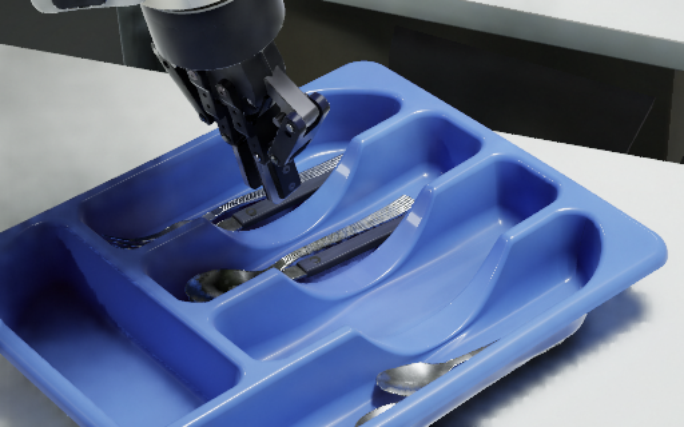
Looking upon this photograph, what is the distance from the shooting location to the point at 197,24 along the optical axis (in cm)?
106.8

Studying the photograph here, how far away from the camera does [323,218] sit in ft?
4.208

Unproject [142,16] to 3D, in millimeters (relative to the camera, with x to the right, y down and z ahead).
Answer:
(-163, -161, 1644)

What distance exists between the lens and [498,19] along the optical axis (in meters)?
1.460

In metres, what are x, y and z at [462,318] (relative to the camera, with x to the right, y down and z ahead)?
(0.072, 0.062, 1.199)

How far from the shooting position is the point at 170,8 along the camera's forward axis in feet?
3.450

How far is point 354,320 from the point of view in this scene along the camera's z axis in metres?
1.212

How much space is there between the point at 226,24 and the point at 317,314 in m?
0.216

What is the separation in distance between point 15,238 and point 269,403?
207 millimetres

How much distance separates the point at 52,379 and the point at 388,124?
0.303 meters

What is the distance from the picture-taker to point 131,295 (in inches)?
46.63

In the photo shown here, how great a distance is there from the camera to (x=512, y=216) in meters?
1.280

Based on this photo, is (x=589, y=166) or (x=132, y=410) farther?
(x=589, y=166)

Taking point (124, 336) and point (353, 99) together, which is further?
point (353, 99)

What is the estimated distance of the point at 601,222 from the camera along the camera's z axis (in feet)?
3.958

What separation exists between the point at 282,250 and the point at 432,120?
134 mm

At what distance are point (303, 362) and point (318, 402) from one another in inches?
1.22

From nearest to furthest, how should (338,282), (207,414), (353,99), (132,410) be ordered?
(207,414)
(132,410)
(338,282)
(353,99)

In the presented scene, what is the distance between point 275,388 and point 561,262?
0.220 m

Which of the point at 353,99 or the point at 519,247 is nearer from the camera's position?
the point at 519,247

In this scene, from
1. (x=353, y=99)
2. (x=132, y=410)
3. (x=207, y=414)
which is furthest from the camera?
(x=353, y=99)

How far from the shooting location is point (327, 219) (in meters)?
1.284

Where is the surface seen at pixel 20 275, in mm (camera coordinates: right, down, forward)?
(-194, 38, 1219)
